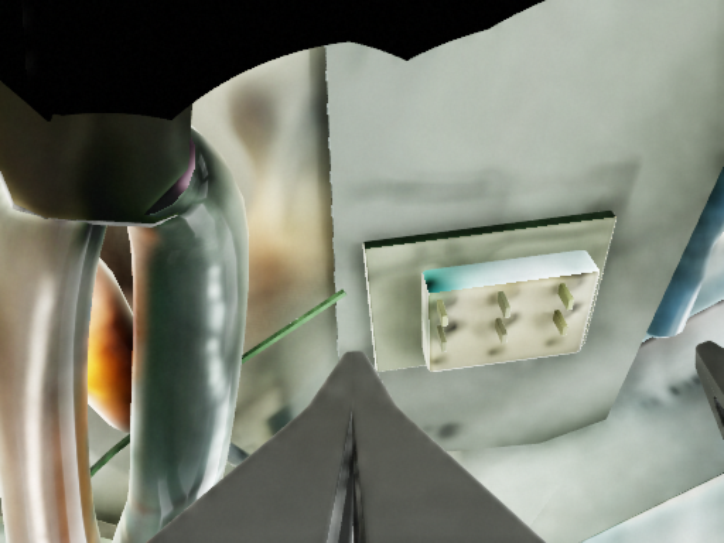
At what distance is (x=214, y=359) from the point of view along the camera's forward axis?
0.13 m

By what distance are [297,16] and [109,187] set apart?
85mm

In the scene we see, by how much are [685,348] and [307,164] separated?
180mm

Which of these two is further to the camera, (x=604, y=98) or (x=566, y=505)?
(x=566, y=505)

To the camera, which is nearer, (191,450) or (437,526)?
(437,526)

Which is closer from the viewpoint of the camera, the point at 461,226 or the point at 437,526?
the point at 437,526

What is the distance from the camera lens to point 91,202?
3.59 inches

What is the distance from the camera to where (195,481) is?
0.14 meters

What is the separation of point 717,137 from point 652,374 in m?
0.12

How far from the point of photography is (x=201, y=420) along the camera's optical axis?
0.13m

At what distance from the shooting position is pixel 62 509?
0.13 metres

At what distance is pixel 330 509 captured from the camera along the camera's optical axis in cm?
6.1

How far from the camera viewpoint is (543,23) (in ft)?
0.40

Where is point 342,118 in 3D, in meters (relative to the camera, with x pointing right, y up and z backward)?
(-0.005, 0.037, -0.132)

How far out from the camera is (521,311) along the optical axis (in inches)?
6.28

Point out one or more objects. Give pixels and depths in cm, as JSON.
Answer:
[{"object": "green twisted wires", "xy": [337, 296], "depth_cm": 15.2}, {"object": "cream socket block", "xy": [514, 296], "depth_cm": 15.5}]

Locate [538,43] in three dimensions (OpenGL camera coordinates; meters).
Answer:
(0.040, 0.052, -0.125)

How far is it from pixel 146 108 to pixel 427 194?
13.5cm
